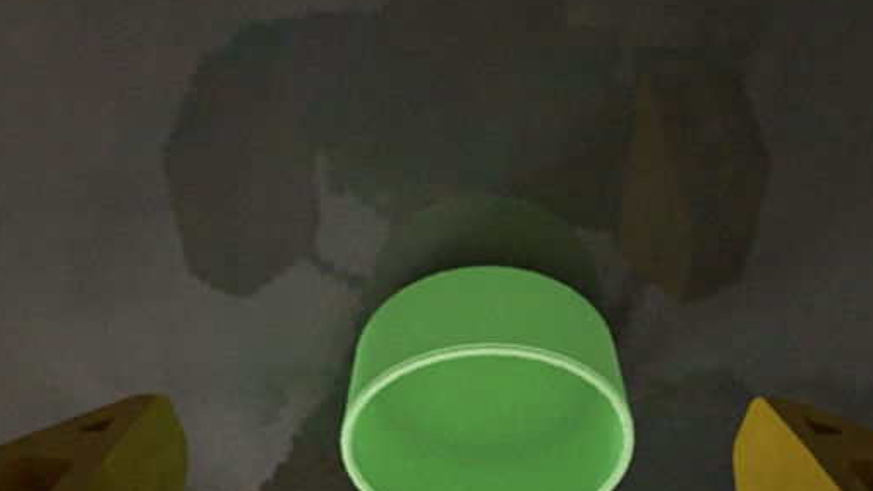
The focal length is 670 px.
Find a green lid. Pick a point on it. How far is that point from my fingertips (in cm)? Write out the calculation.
Where the fingertips would meet: pixel (460, 430), depth ≈ 10.2 cm
Green lid: pixel (484, 380), depth ≈ 11.9 cm
Forward = object depth - fingertip depth = 11.9 - 10.2 = 1.7 cm
Right of the fingertips ≈ 0.4 cm
Down from the fingertips ≈ -0.7 cm
Straight-line distance = √(forward² + right² + down²) = √(1.7² + 0.4² + (-0.7)²) = 1.9 cm
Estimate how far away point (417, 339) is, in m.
0.094
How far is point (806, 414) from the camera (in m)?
0.089
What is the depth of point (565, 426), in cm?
12.7
